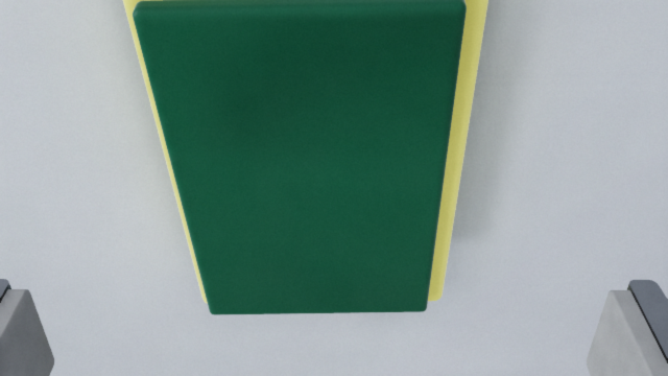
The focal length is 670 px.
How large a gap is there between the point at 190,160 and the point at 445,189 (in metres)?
0.06

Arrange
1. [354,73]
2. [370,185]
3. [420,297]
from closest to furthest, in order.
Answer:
[354,73], [370,185], [420,297]

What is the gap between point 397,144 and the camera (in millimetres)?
136

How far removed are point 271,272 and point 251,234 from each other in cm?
1.5

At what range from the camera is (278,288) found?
170 mm

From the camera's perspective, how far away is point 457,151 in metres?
0.14

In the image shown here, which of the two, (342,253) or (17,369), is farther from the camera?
(342,253)

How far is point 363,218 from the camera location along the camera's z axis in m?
0.15

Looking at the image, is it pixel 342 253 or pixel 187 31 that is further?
pixel 342 253

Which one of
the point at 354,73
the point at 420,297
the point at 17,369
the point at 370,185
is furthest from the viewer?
the point at 420,297

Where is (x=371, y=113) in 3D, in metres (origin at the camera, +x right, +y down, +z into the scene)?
(0.007, -0.014, 0.130)

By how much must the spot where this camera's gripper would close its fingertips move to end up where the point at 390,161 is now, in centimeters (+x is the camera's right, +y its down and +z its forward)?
(1.4, -2.8, 3.1)

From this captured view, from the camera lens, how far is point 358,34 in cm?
11.8

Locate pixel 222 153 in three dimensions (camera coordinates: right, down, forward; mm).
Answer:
(-23, -7, 137)

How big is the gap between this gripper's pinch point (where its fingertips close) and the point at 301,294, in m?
0.06

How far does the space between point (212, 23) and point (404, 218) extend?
62 mm

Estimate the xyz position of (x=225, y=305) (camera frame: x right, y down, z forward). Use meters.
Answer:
(-0.028, 0.031, 0.175)

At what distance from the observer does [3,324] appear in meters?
0.10

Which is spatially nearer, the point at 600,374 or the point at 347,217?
the point at 600,374

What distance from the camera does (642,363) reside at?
0.09 meters

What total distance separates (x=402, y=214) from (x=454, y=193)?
0.044 feet

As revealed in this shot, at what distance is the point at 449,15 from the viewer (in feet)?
0.38

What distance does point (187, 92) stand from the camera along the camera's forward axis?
127mm

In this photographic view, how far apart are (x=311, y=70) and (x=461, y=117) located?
0.03 metres

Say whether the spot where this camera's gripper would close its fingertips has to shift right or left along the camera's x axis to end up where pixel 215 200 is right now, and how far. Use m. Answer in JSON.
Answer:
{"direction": "left", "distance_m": 0.024}
